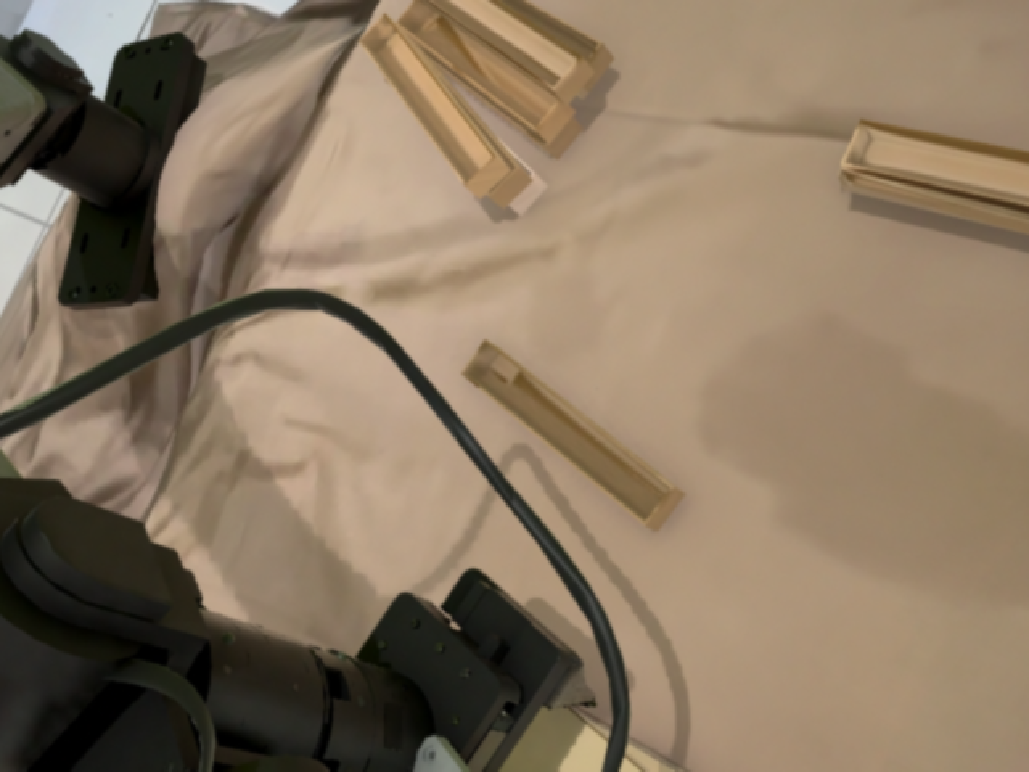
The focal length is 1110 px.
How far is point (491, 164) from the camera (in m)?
0.565
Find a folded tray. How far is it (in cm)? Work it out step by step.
Position in the image: (520, 34)
Opposite edges: (494, 54), (522, 16)
Span in pixels = sqrt((522 - 494)**2 + (54 - 16)**2) = 47 px
True span ~ 2.4 cm
Depth = focal length * true span / span in pixels = 1110 * 2.4 / 47 = 56.7 cm
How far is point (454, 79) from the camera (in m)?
0.646
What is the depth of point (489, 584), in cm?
43.9
